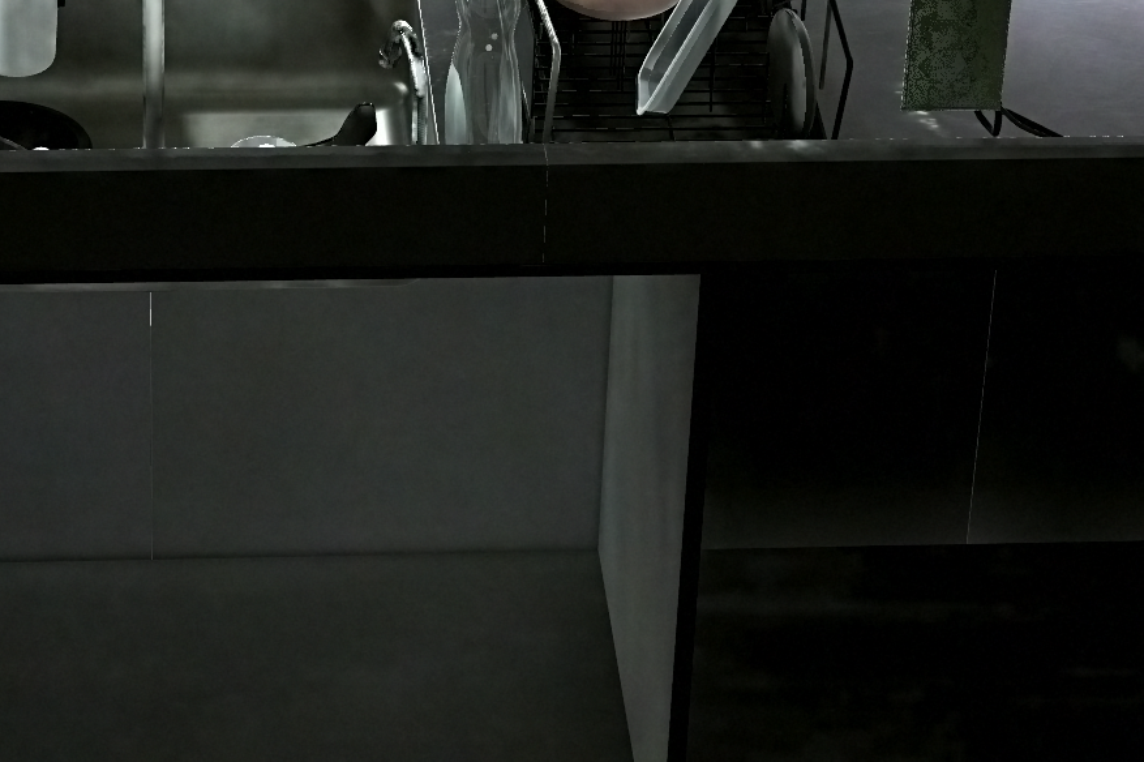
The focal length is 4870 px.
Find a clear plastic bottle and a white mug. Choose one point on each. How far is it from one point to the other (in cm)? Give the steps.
Clear plastic bottle: at (481, 51), depth ≈ 432.2 cm
White mug: at (24, 3), depth ≈ 457.3 cm
Gap in the image plane ≈ 43.3 cm
Depth gap = 457.3 − 432.2 = 25.1 cm
Total distance = √(gap in the image plane² + depth gap²) = √(43.3² + 25.1²) = 50.0 cm
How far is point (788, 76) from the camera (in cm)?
442.5
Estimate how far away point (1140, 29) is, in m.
4.761
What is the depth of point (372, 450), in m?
5.194
